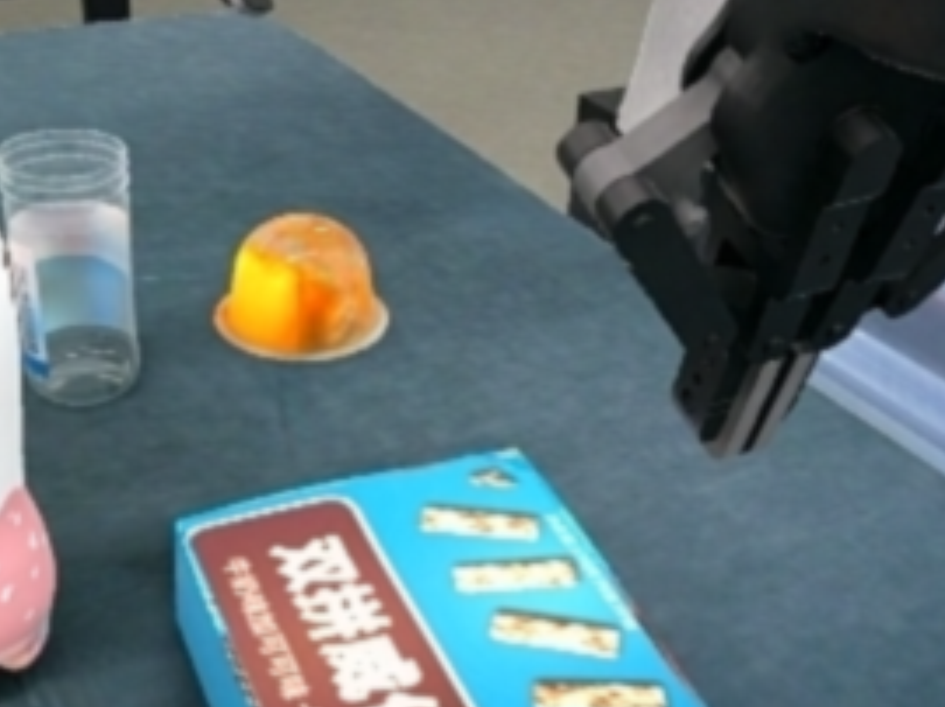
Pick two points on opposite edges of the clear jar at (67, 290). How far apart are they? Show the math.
Actual span ≈ 12.5 cm
Edge pixels: (59, 130), (74, 405)
Apparent span = √((74 − 59)² + (405 − 130)²) = 275 px
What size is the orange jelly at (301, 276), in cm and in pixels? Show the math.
Actual span ≈ 7.5 cm
Edge pixels: (301, 214), (301, 360)
Apparent span = 360 − 214 = 146 px
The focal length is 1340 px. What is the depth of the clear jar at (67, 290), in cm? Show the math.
Distance from the camera = focal length × actual span ÷ apparent span = 1340 × 12.5 ÷ 275 = 60.9 cm
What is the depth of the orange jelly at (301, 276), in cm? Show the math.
Distance from the camera = focal length × actual span ÷ apparent span = 1340 × 7.5 ÷ 146 = 68.8 cm
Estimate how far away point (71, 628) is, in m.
0.50
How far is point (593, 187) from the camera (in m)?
0.25
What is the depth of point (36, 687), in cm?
47.4
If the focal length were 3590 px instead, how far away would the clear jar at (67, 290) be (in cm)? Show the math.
Distance from the camera = focal length × actual span ÷ apparent span = 3590 × 12.5 ÷ 275 = 163.2 cm
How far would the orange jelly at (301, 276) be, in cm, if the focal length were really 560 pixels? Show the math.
Distance from the camera = focal length × actual span ÷ apparent span = 560 × 7.5 ÷ 146 = 28.8 cm
